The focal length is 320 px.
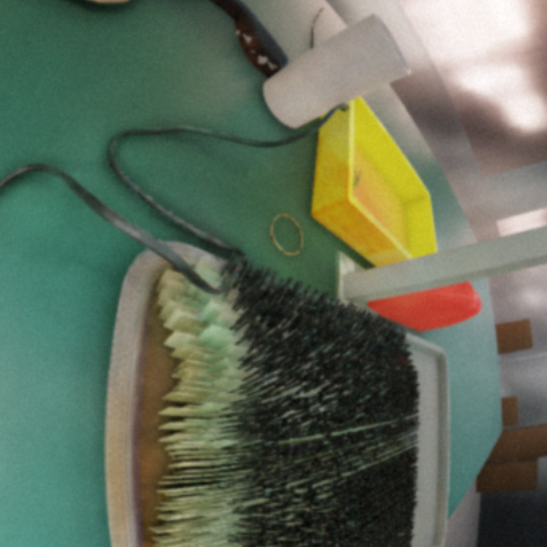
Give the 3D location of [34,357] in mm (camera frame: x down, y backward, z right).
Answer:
(43, -129, -127)

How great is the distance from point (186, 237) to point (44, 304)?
4.27 inches

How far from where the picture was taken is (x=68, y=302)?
0.151m

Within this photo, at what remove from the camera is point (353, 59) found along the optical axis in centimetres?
24.5

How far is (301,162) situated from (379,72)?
5.34 inches

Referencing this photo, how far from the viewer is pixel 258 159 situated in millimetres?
294

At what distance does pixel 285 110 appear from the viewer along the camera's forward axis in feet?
1.030

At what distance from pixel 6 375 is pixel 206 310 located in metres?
0.125

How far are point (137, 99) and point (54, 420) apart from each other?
0.217 meters

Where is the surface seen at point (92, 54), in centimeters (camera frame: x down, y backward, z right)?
(-16.1, -17.3, -14.5)

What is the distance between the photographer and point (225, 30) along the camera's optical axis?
290 millimetres

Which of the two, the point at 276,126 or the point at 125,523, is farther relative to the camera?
the point at 276,126

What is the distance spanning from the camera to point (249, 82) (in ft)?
1.004

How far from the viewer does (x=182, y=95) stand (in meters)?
0.235

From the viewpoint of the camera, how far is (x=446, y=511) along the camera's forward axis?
1.402 ft

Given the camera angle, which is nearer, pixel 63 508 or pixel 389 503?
pixel 63 508

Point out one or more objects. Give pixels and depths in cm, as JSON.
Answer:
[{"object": "black power cord", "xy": [182, 268], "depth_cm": 10.8}, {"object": "white cup", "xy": [337, 72], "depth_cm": 26.1}]
